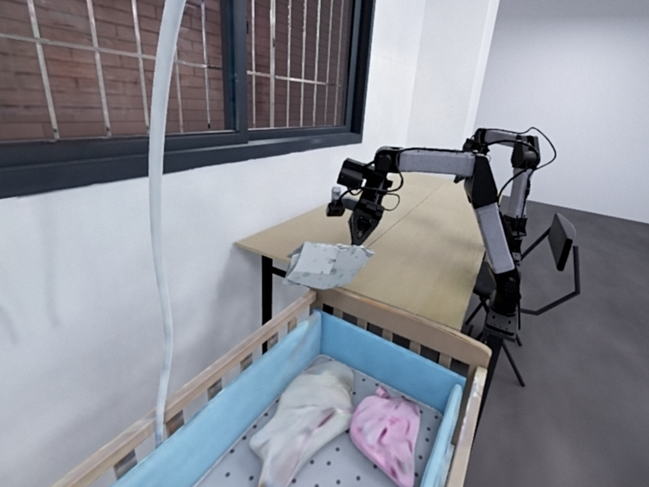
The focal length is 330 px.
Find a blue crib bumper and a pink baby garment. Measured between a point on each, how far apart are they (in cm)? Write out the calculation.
Blue crib bumper: pixel (259, 379), depth ≈ 76.5 cm
Pink baby garment: pixel (373, 433), depth ≈ 73.7 cm
Offset in the image plane ≈ 28.7 cm
Depth offset = 76.5 − 73.7 = 2.8 cm
Distance = √(offset in the image plane² + depth offset²) = √(28.7² + 2.8²) = 28.8 cm
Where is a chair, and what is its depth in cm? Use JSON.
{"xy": [559, 234], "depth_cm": 148.3}
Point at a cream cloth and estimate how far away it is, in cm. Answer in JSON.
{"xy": [300, 411], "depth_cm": 77.1}
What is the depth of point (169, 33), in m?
0.262
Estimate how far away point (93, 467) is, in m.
0.504
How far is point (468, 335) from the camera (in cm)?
169.0
